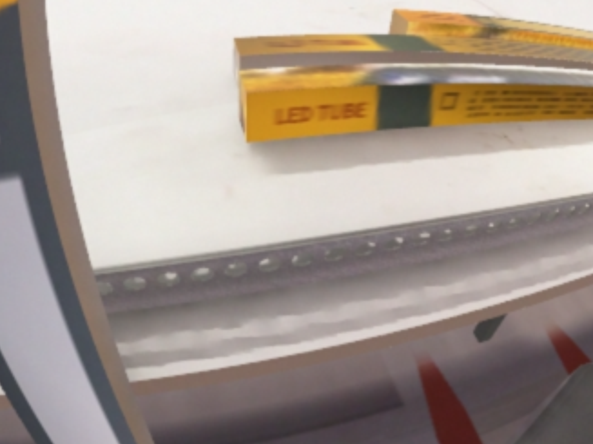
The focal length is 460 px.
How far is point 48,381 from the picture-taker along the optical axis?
6.72 inches

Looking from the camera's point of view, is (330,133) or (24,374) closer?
(24,374)

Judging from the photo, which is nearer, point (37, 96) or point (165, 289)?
point (37, 96)

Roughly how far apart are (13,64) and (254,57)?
12.98 inches

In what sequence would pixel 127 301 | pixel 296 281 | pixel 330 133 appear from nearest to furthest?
pixel 127 301 → pixel 296 281 → pixel 330 133

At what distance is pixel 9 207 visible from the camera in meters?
0.136

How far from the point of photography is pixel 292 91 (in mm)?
362

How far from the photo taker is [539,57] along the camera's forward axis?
19.77 inches

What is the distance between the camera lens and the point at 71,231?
16.2cm

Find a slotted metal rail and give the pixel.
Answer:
[251, 274]

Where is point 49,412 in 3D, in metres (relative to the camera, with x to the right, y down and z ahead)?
(-0.114, 0.087, 0.178)

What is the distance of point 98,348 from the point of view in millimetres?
174

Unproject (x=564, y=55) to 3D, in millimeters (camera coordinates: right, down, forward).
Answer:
(366, -229, 526)

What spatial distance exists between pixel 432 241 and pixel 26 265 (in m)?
0.231

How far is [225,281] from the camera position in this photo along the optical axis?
0.260 metres

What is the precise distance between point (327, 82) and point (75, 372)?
0.971 feet

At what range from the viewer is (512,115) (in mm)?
443

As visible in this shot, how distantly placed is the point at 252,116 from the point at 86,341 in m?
0.247
